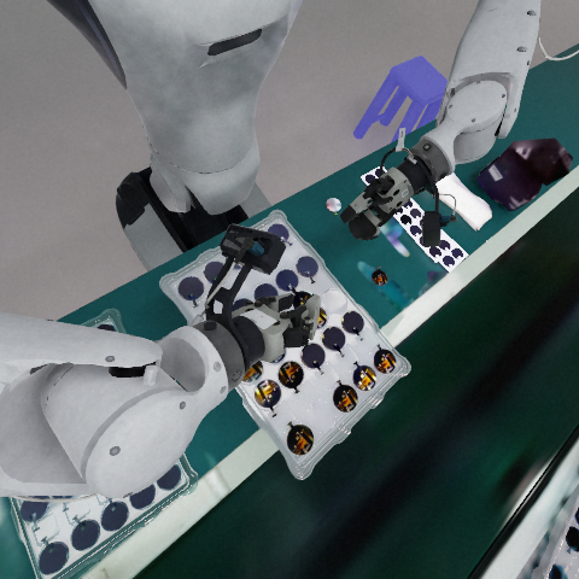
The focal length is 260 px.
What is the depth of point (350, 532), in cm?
54.1
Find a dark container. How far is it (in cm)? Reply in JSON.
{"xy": [522, 159], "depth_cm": 75.4}
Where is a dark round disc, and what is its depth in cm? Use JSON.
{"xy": [85, 538], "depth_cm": 46.6}
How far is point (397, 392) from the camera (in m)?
0.641
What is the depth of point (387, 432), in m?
0.610
